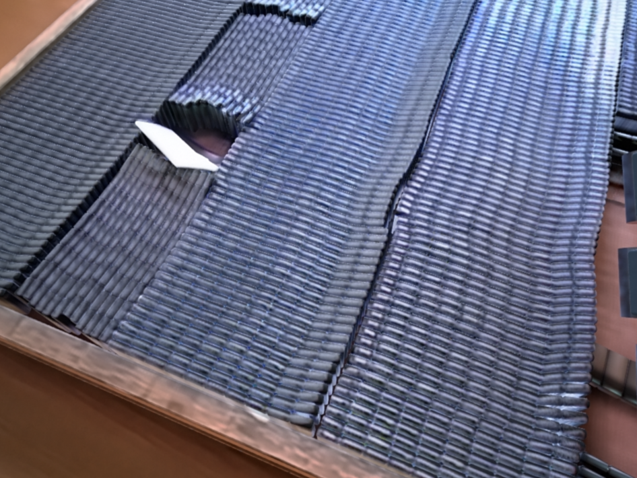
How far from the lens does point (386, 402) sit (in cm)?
16.2

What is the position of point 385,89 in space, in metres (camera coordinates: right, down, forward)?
(0.034, -0.077, 0.241)

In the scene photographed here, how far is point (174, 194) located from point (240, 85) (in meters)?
0.073

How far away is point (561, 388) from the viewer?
16.1cm

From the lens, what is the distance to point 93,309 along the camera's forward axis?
0.596 feet

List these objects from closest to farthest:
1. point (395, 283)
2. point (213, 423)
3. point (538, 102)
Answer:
point (213, 423), point (395, 283), point (538, 102)

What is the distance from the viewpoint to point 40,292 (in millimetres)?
186

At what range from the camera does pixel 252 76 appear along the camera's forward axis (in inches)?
9.81

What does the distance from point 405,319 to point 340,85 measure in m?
0.129

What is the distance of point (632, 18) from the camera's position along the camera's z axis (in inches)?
10.50

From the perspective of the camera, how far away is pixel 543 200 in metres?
0.204

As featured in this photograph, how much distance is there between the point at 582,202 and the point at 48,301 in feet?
0.728

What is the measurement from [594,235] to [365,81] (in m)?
0.130

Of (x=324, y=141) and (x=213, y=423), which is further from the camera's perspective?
(x=324, y=141)

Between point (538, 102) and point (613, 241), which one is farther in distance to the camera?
point (538, 102)

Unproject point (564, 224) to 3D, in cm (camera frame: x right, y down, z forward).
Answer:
(10.3, -0.6, 19.6)

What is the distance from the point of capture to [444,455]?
153mm
